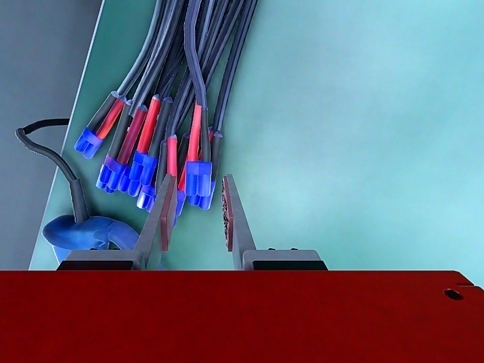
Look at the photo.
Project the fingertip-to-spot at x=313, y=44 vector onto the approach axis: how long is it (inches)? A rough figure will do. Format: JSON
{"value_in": 1}
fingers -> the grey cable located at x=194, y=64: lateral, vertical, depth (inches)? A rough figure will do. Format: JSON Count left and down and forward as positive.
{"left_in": 0, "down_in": -3, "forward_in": 1}
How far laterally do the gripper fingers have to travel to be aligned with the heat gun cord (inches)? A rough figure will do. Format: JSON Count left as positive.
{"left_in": 6}
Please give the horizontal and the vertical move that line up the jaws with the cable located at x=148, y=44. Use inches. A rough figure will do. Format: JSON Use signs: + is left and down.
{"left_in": 1, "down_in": -3}
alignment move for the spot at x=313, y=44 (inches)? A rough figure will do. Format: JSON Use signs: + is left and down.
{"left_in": -3, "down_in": -3}
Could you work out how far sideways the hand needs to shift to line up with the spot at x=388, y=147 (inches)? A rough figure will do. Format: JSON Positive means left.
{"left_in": -5}
